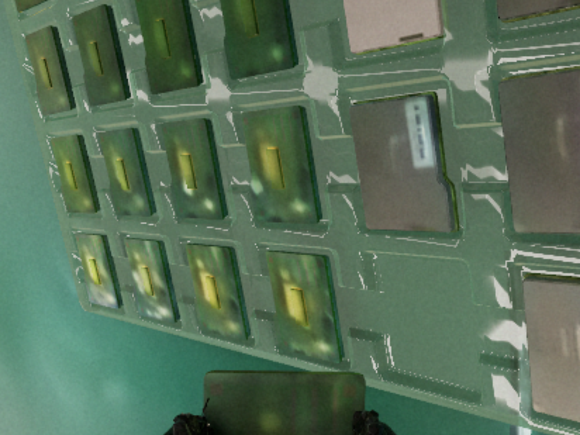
Give the depth of point (258, 158) relative to the camera. -> Looks like 18.3 centimetres.
For this image, determine the depth of point (293, 376). -> Approximately 9.4 centimetres.
What's the 3D distance point (152, 210) to point (293, 376)? -> approx 14.8 centimetres
Tell me the distance from the viewpoint to point (337, 320). -> 18.0 centimetres or so.
